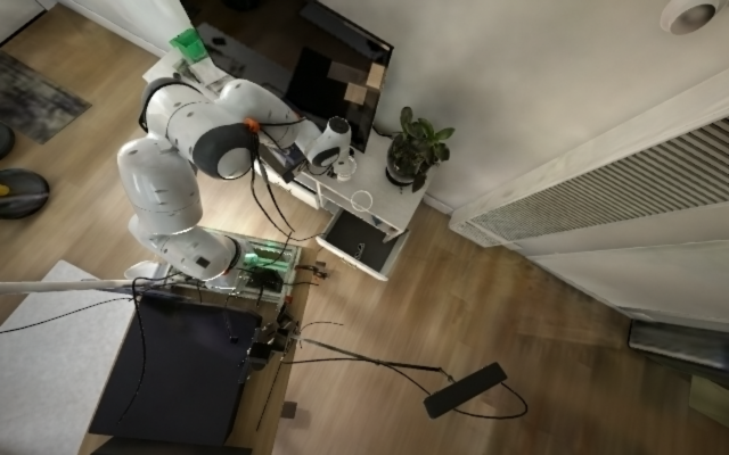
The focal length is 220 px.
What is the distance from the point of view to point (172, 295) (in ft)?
2.834

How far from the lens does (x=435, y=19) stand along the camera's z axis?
2.457ft

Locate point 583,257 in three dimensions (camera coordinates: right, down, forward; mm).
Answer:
(1535, 211, 1538)

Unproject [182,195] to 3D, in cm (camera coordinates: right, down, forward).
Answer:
(-34.6, -6.2, 41.9)

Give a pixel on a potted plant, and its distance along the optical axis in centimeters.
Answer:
(401, 162), 90.7 centimeters

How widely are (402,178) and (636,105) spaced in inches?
31.07

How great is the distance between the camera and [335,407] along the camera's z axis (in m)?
1.513

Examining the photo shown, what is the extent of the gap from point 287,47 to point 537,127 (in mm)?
1054

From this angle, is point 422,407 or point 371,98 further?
point 422,407

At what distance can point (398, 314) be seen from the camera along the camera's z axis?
1.695 meters

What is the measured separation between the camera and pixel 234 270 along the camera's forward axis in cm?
80.6

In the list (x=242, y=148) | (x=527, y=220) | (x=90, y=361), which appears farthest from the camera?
(x=90, y=361)

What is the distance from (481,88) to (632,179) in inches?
23.92

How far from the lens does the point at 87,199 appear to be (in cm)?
157.0

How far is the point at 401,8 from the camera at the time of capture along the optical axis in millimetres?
766

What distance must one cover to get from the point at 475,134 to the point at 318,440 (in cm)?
209.5

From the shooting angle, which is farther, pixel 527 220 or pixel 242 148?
pixel 527 220

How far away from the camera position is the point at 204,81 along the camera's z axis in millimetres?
1204
